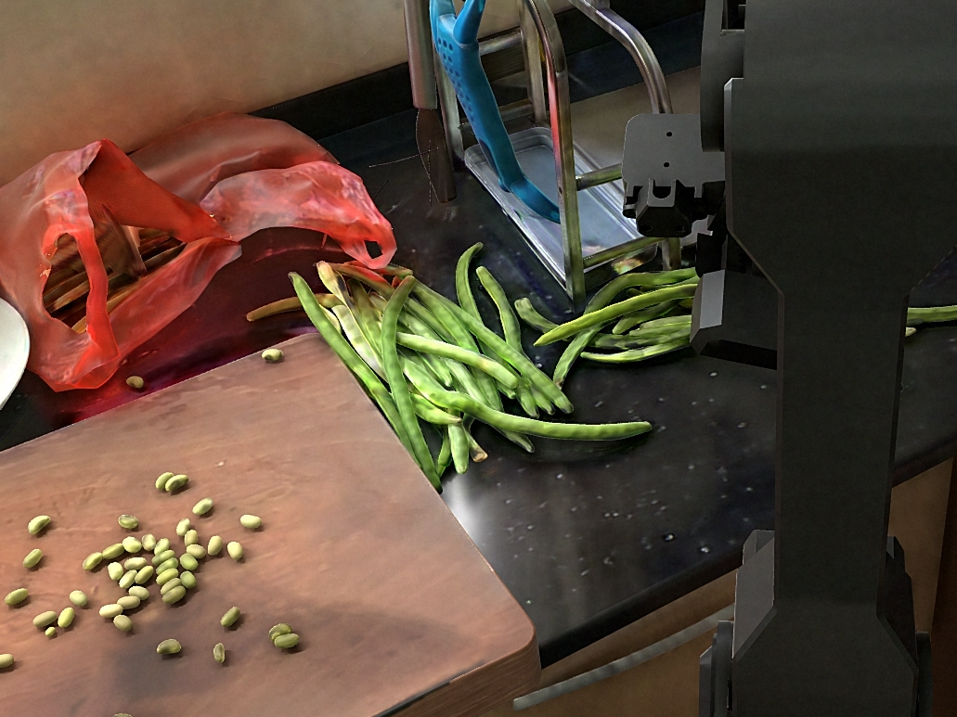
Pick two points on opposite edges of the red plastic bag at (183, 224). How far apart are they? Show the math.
Physical span ≈ 23.4 cm
Endpoints: (4, 299), (337, 160)
Span in the image = √((337 − 4)² + (299 − 160)²) = 361 px
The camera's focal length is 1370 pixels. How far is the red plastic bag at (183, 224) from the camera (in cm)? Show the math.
Distance = focal length × physical span / span in the image = 1370 × 23.4 / 361 = 88.8 cm
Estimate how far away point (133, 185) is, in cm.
89.4
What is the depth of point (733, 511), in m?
0.77
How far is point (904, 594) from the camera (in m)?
0.52
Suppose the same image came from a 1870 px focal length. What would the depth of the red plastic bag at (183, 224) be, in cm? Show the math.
Distance = focal length × physical span / span in the image = 1870 × 23.4 / 361 = 121.2 cm
